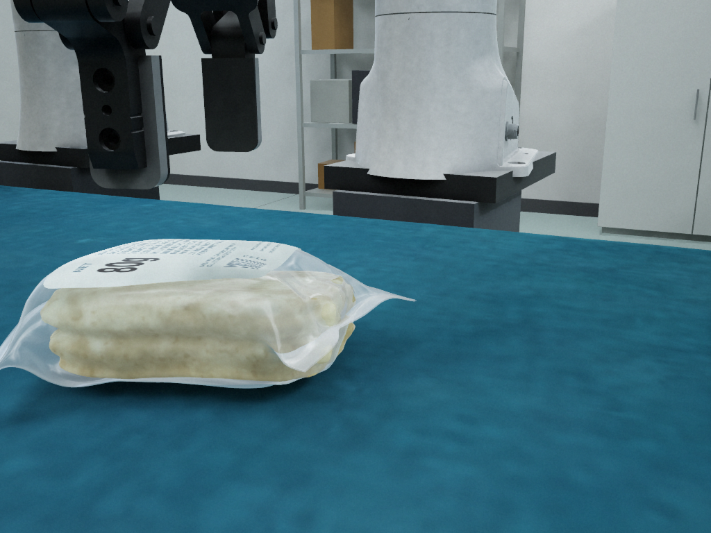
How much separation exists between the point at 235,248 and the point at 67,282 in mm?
59

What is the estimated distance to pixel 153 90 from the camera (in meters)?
0.199

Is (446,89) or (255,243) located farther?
(446,89)

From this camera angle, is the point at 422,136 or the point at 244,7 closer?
the point at 244,7

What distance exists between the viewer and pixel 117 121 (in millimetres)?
196

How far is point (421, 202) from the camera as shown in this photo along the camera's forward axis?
24.65 inches

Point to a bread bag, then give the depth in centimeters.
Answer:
(126, 318), 23.0 centimeters

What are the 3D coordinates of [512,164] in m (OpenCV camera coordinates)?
(0.144, -0.094, 0.649)

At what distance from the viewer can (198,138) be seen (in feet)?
3.286

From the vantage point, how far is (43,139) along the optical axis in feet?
2.810

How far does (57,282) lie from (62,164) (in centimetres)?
67.7

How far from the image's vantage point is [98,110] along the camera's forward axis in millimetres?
196

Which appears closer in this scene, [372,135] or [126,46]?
[126,46]

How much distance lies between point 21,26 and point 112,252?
0.711 meters

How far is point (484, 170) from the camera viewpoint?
630 mm

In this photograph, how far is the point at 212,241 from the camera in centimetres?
27.7

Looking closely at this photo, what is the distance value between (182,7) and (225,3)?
0.018 m

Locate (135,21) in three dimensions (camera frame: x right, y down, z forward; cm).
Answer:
(-5.8, -6.5, 18.7)
